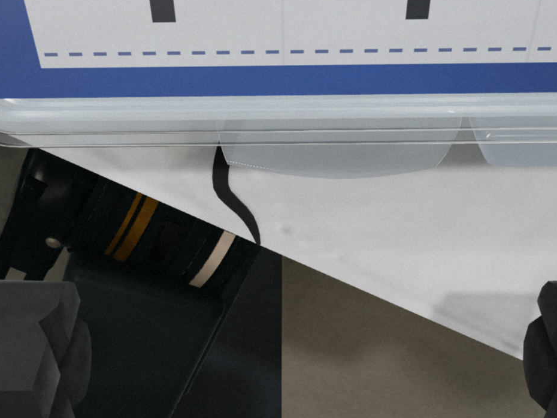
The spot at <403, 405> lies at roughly one hundred thirty-nine centimetres from the camera.
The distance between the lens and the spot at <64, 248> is one hundred thirteen centimetres.
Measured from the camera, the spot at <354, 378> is one hundred thirty-four centimetres away.
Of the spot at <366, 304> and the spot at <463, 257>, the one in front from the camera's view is the spot at <463, 257>.
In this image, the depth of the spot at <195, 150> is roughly ten centimetres.
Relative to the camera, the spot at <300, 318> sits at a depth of one hundred twenty-three centimetres.
